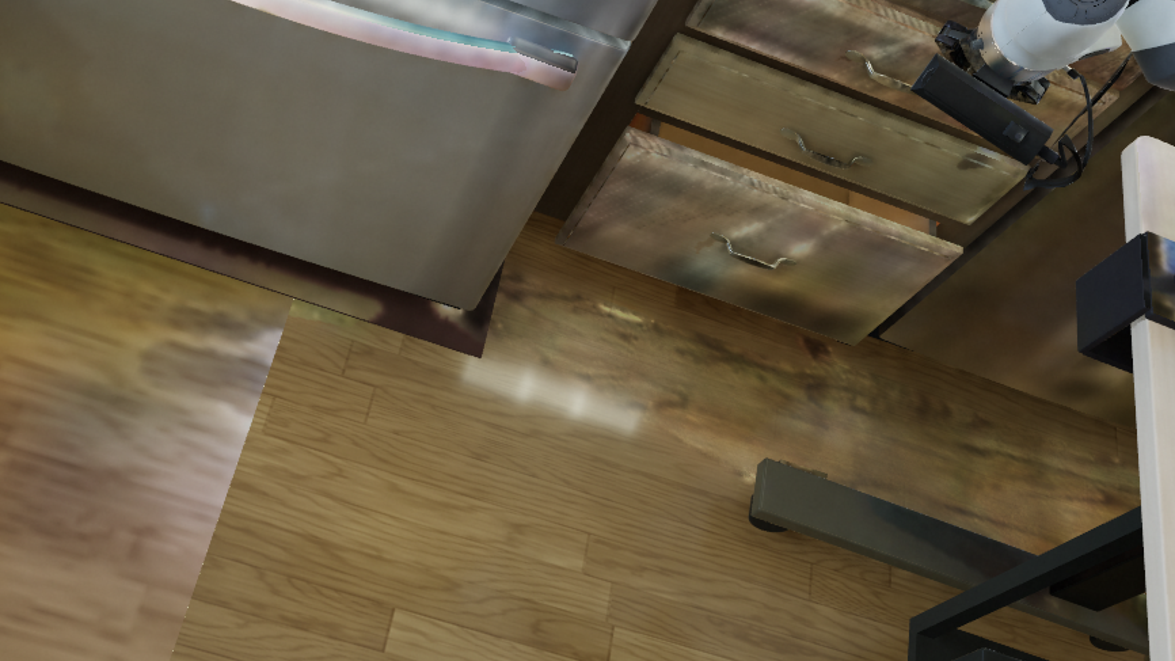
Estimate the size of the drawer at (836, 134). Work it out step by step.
Real size ≈ 48.1 cm
Opposite edges: (653, 66), (1001, 197)
Apparent size = √((1001 - 653)² + (197 - 66)²) = 372 px
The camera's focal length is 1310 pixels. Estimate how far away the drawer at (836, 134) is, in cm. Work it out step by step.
Distance = focal length · real size / apparent size = 1310 · 48.1 / 372 = 169.4 cm
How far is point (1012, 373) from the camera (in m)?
1.982
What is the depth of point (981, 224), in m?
1.753
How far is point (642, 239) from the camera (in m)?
1.824
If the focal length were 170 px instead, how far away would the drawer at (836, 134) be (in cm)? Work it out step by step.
Distance = focal length · real size / apparent size = 170 · 48.1 / 372 = 22.0 cm
